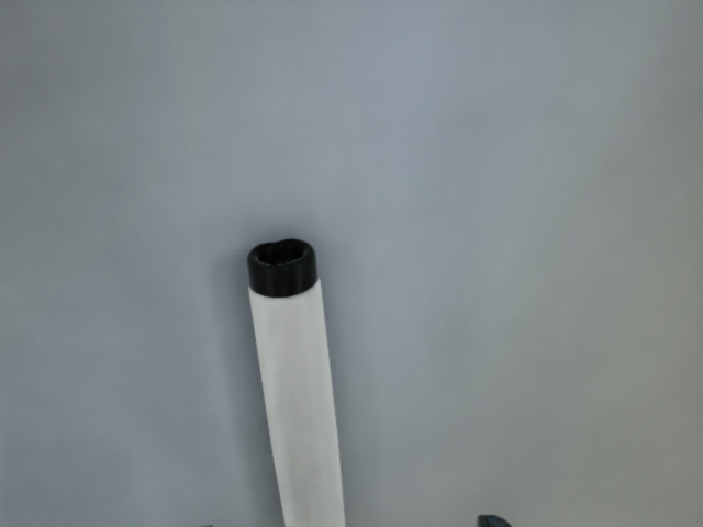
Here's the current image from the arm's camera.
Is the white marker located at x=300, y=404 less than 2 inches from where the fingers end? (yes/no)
yes
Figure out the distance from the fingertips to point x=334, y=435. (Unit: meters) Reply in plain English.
Measured at the fingertips, my distance to point x=334, y=435 is 0.02 meters.
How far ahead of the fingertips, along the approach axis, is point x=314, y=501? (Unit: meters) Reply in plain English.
The forward distance from the fingertips along the gripper's pointing direction to point x=314, y=501 is 0.01 meters.
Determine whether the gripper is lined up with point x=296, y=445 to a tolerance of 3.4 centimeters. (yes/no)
yes
